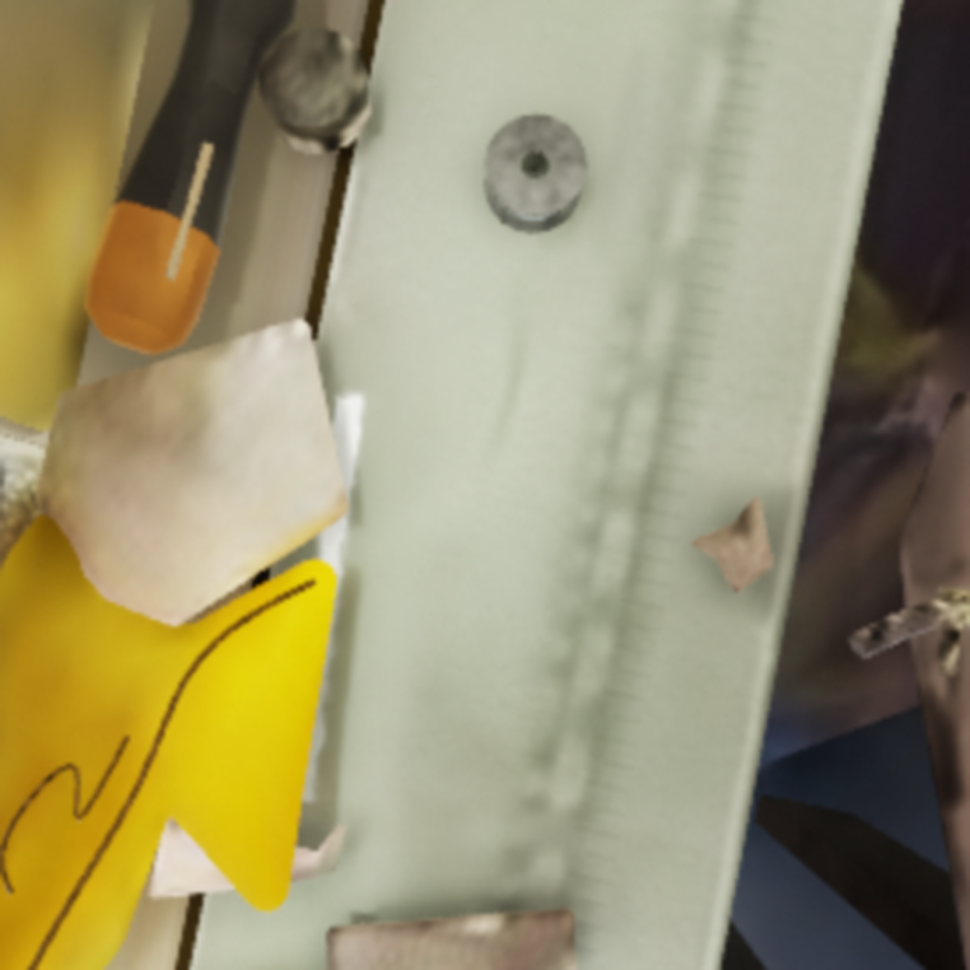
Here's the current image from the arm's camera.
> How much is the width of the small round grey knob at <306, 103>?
About 2.4 cm
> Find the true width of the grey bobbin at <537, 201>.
About 2.0 cm
